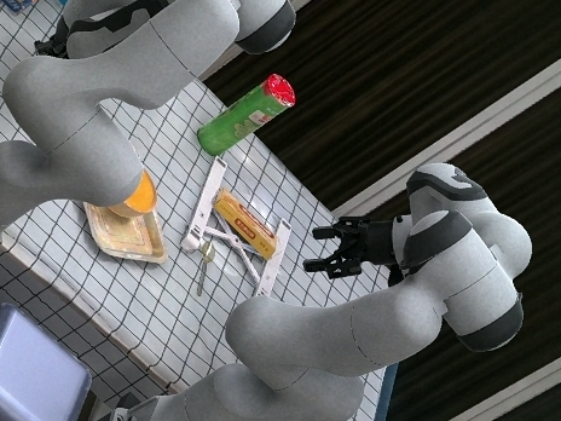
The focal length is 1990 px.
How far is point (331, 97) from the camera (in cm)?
437.0
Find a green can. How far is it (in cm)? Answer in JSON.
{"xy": [232, 119], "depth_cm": 379.1}
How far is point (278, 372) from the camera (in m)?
3.030
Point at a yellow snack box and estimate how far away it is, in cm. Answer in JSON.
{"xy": [225, 205], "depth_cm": 372.9}
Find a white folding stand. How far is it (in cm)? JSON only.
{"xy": [273, 261], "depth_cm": 379.6}
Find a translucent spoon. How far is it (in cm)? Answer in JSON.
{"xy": [208, 244], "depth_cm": 367.8}
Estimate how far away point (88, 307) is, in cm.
335.9
